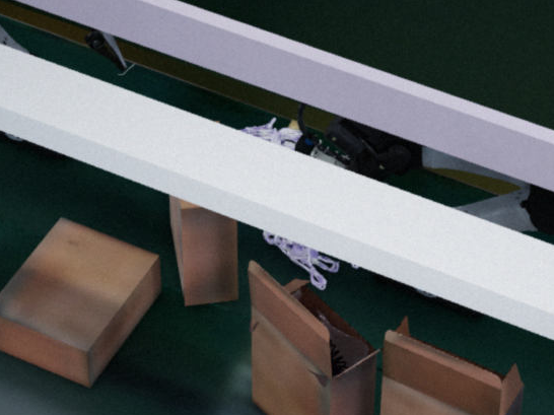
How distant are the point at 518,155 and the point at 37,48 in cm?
127.0

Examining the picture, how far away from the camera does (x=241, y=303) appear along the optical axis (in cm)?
359.6

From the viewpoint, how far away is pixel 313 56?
3.132m

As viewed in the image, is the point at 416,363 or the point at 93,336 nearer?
the point at 416,363

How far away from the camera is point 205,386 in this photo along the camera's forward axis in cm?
348.2

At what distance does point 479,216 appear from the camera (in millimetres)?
3427

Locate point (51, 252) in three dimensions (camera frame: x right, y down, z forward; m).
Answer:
(-0.370, 0.073, 3.559)

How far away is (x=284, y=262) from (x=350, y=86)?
0.604 metres

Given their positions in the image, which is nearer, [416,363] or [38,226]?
[416,363]

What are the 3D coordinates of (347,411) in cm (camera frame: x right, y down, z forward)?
(10.6, 30.8, 328.0)

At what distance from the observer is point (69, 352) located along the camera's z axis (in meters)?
3.436

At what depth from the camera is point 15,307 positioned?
3476mm

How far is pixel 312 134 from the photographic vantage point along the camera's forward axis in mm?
3478

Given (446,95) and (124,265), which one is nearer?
(446,95)

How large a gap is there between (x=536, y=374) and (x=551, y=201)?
33.4 centimetres

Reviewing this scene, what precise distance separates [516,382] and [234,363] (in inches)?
21.40

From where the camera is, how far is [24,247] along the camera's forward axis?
12.106 feet
